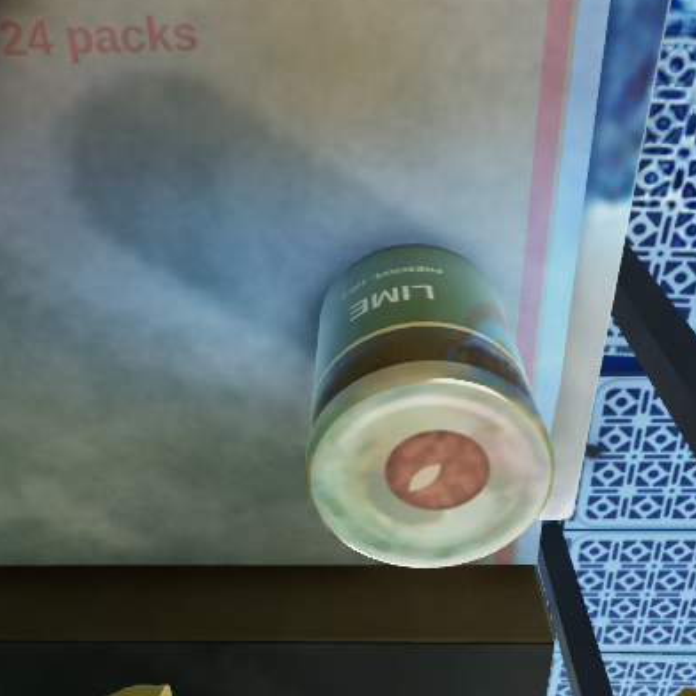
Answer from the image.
<question>I want the one farther from the camera, the jar near (432, 474) or the point at (691, 574).</question>
<answer>The point at (691, 574)</answer>
<question>Could you check if the point at (173, 499) is closer to the camera than 0.4 m? Yes or no?</question>
<answer>Yes</answer>
<question>Please determine whether the point at (643, 695) is closer to the camera than the point at (478, 205). Yes or no?</question>
<answer>No</answer>
